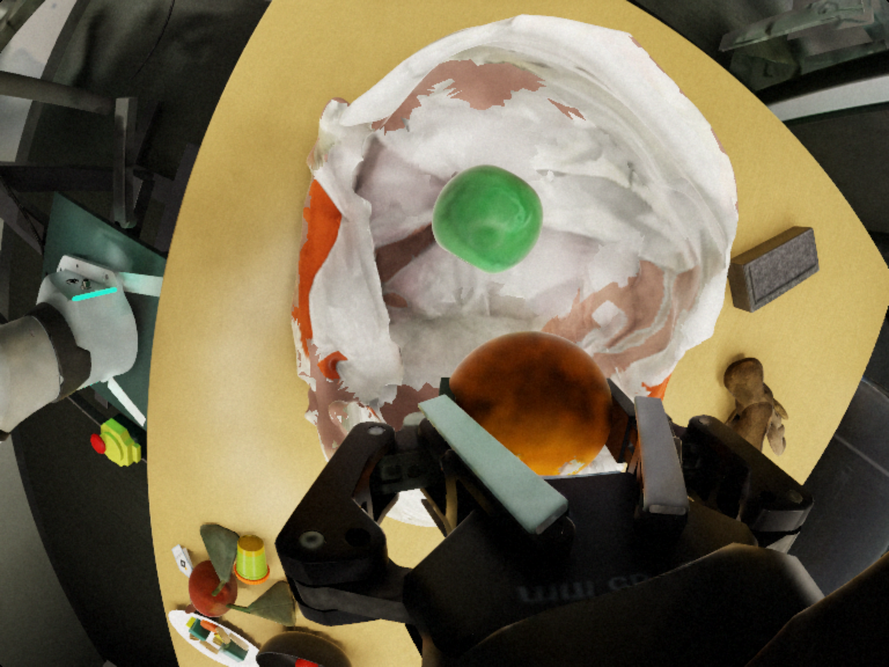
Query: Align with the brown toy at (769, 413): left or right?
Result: Right
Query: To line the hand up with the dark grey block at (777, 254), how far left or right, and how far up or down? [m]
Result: 0.287 meters right; 0.072 meters up
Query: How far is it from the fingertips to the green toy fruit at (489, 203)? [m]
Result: ~0.119 meters
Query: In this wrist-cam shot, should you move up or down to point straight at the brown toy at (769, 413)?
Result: Down
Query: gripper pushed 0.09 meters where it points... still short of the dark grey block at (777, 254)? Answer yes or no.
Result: Yes
